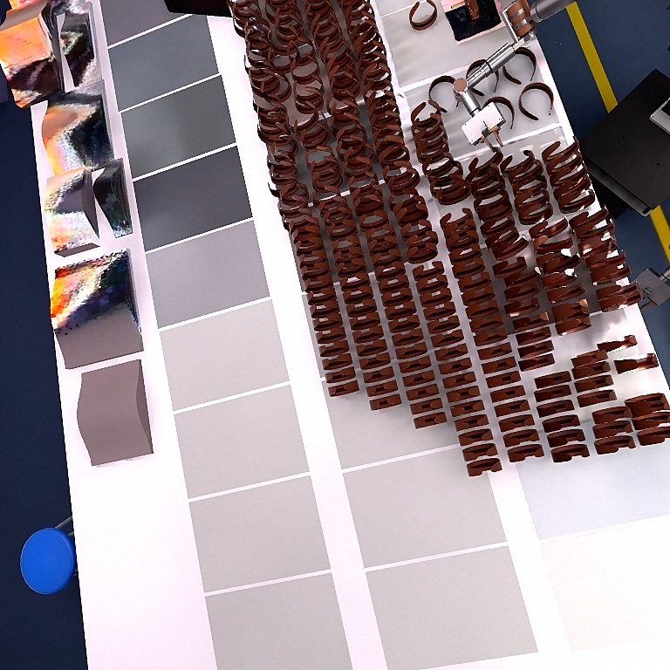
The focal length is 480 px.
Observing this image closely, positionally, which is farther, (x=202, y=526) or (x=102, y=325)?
(x=102, y=325)

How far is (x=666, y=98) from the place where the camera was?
7.301ft

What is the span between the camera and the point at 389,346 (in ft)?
6.471

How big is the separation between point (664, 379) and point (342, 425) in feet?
4.001

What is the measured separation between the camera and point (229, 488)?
2.028 meters

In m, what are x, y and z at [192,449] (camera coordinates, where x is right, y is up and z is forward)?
(-0.624, -0.502, 2.085)

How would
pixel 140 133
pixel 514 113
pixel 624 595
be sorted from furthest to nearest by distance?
pixel 140 133 > pixel 514 113 > pixel 624 595

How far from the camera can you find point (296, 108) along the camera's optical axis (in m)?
2.207

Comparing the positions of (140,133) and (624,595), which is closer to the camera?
(624,595)

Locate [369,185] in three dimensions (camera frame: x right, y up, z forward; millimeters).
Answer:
(150, 651, 2073)

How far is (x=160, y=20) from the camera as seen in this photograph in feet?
7.973

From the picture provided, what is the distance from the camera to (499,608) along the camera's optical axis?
1762 millimetres

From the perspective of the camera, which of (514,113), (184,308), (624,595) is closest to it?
(624,595)

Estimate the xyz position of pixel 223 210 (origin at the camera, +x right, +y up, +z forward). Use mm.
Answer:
(-516, 577, 2211)

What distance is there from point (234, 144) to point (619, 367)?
1.887m

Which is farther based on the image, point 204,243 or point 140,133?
point 140,133

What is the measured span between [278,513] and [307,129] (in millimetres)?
1690

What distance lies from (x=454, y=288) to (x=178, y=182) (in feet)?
4.553

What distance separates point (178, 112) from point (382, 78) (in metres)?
1.001

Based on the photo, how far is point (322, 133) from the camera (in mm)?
2145

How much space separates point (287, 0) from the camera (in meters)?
2.276

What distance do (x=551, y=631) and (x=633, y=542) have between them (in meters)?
0.435

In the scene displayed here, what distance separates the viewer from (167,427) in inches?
83.66
